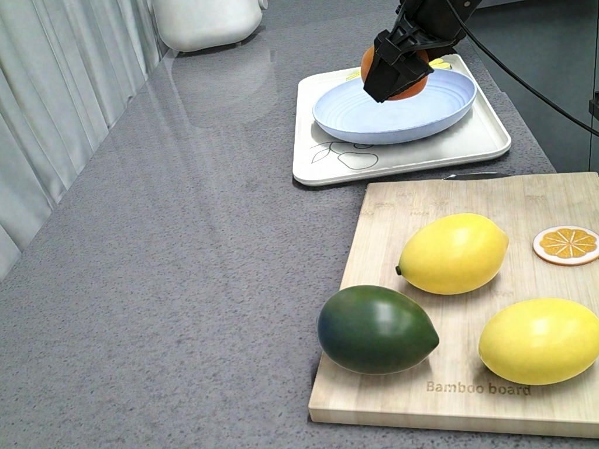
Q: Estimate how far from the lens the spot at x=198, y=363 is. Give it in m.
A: 0.535 m
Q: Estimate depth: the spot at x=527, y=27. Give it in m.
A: 1.468 m
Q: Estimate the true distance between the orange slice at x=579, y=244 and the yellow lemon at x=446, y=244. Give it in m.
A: 0.137 m
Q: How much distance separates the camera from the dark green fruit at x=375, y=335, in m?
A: 0.426 m
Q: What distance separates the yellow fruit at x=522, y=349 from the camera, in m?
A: 0.400 m
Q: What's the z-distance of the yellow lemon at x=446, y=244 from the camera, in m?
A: 0.488 m
